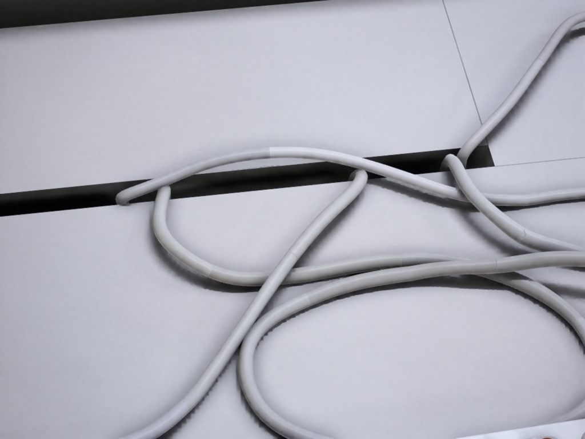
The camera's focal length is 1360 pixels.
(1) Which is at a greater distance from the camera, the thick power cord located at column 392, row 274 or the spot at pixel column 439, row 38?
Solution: The spot at pixel column 439, row 38.
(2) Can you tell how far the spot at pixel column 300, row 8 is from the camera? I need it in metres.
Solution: Roughly 1.024 m.
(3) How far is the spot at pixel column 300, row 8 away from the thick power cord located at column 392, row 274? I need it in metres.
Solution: Roughly 0.259 m.
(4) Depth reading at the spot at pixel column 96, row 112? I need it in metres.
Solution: Roughly 0.955 m.
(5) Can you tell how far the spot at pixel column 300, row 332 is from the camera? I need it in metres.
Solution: Roughly 0.847 m.
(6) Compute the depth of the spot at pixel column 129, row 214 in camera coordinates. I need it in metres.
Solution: Roughly 0.900 m.
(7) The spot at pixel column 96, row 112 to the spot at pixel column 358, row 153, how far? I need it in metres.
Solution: Roughly 0.187 m.
